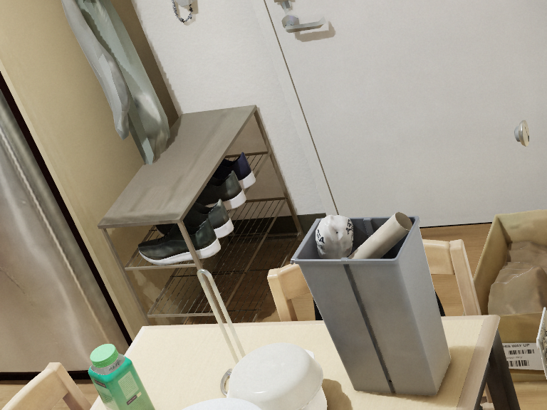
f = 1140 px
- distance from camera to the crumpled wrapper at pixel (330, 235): 2.22 meters
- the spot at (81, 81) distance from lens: 3.75 meters
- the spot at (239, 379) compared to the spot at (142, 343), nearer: The spot at (239, 379)
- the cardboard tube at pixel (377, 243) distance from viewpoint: 2.19 meters
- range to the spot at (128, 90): 3.87 meters
